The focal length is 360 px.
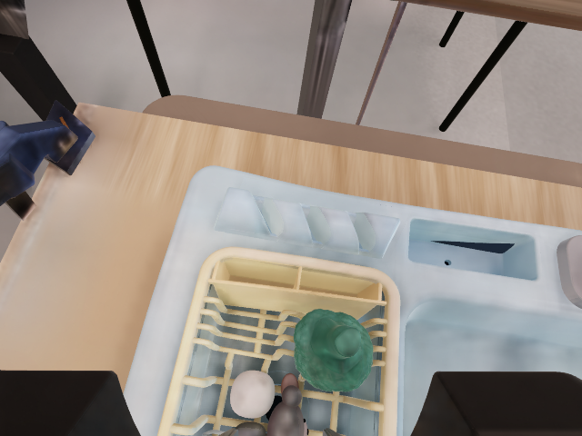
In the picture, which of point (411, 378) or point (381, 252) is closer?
point (381, 252)

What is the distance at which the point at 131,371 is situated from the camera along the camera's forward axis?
21.4cm

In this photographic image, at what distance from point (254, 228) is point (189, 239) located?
4.5 centimetres

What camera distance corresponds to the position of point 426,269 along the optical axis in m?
0.252

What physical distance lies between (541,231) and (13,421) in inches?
12.54

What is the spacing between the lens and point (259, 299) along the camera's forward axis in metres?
0.247

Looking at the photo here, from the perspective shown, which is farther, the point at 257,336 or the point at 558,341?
the point at 558,341

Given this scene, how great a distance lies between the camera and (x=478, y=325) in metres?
0.277

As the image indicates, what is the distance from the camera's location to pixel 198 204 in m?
0.258

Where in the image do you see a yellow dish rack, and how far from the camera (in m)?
(282, 275), 0.259 m

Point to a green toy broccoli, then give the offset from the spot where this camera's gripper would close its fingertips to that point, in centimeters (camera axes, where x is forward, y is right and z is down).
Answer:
(325,336), offset (6.3, 2.3, -1.9)

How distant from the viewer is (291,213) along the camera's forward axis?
23.8 centimetres

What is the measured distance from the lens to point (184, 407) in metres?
0.214

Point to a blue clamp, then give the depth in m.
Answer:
(48, 140), 0.311 m

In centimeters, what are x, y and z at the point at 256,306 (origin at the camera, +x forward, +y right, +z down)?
(26.0, -2.5, 6.4)

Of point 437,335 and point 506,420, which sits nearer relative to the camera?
point 506,420

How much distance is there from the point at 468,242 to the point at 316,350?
16.6 centimetres

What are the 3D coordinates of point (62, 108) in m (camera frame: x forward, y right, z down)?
(0.370, -0.234, -0.112)

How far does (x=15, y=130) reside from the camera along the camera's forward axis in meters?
0.285

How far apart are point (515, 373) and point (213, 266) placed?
203mm
